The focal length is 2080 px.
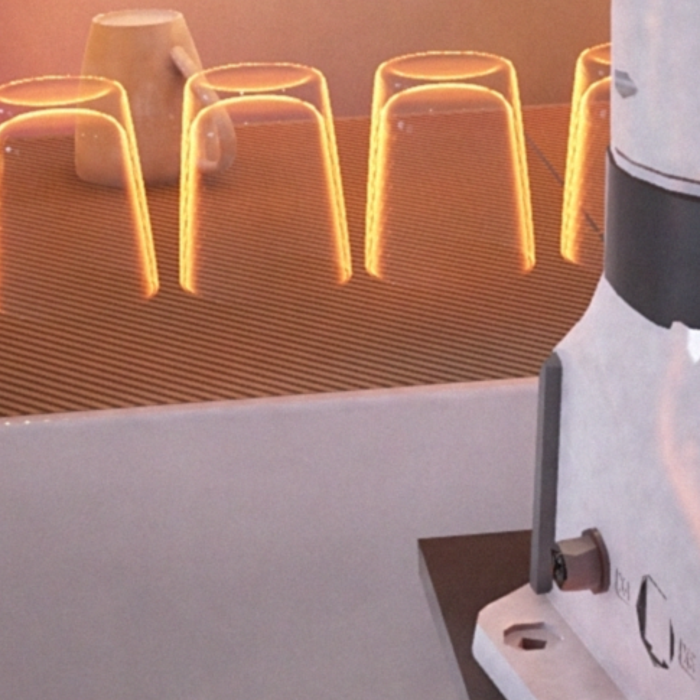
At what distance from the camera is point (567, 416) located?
0.551m

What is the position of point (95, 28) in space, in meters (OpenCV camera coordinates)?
(-0.134, -0.170, 1.099)

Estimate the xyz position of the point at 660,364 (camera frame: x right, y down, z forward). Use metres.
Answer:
(0.076, 0.004, 0.508)

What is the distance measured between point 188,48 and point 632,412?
2.092 feet

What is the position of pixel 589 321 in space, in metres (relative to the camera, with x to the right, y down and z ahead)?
(0.063, -0.008, 0.547)

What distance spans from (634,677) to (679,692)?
0.029 metres

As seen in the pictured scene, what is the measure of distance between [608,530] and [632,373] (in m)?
0.043

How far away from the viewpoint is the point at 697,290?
498mm

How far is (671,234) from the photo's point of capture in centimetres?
50.1

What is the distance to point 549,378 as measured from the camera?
55.2 centimetres

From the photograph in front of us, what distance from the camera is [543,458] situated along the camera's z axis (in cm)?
56.3

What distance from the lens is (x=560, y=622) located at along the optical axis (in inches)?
22.33

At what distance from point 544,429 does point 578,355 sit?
0.091 ft

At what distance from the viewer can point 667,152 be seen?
0.503 meters

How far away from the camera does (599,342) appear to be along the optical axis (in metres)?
0.538

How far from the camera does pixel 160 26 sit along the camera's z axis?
109.2cm
